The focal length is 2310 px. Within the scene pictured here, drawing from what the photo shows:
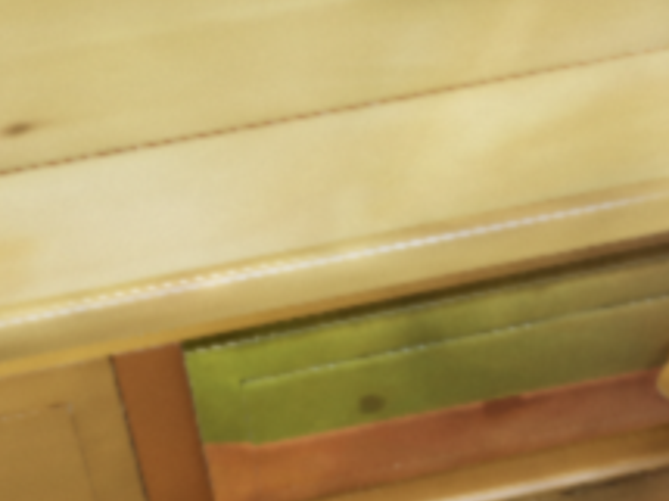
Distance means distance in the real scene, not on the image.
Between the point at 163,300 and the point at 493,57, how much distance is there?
0.671 feet

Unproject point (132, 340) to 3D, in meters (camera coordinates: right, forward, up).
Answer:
(-0.100, 1.157, -0.045)

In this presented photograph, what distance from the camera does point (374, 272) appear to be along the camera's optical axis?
1.069 meters

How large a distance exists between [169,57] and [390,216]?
0.151 meters

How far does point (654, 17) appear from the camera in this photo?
44.53 inches

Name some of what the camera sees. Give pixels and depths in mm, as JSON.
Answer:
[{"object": "wooden drawer", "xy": [511, 350], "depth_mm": 1204}]

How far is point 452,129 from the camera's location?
1096 mm

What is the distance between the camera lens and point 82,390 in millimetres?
1176

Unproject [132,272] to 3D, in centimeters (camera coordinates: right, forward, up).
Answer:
(-9.2, 105.7, -1.0)

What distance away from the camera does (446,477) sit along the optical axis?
1.305 meters

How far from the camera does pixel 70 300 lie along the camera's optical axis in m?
1.051

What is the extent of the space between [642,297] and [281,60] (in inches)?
8.97

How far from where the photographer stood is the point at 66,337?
1.064 m

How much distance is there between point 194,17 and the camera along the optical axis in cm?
115.3
